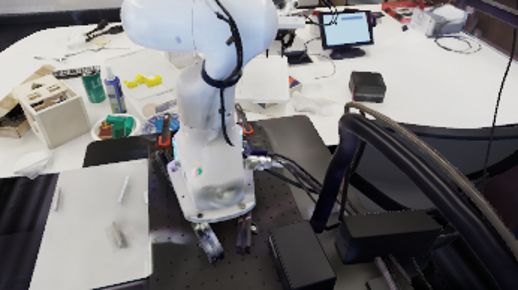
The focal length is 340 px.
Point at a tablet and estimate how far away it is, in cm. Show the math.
Pixel: (352, 21)
Edge pixels: (344, 10), (348, 58)
Apparent size = √((348 − 344)² + (58 − 10)²) = 48 px
Actual size ≈ 21.8 cm
Distance = focal length × actual size / apparent size = 340 × 21.8 / 48 = 154.4 cm
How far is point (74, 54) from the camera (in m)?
1.572
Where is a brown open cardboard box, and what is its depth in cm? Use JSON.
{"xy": [14, 127], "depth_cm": 108.8}
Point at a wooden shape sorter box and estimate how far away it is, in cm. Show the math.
Pixel: (59, 132)
Edge pixels: (28, 120), (80, 95)
Apparent size = √((80 − 28)² + (120 − 95)²) = 58 px
Actual size ≈ 18.5 cm
Distance = focal length × actual size / apparent size = 340 × 18.5 / 58 = 108.4 cm
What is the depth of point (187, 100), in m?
0.608
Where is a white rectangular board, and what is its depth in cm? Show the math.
Pixel: (89, 253)
Edge pixels: (43, 232), (148, 230)
Apparent size = √((148 − 43)² + (232 − 230)²) = 105 px
Actual size ≈ 19.8 cm
Distance = focal length × actual size / apparent size = 340 × 19.8 / 105 = 64.1 cm
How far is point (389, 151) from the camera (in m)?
0.434
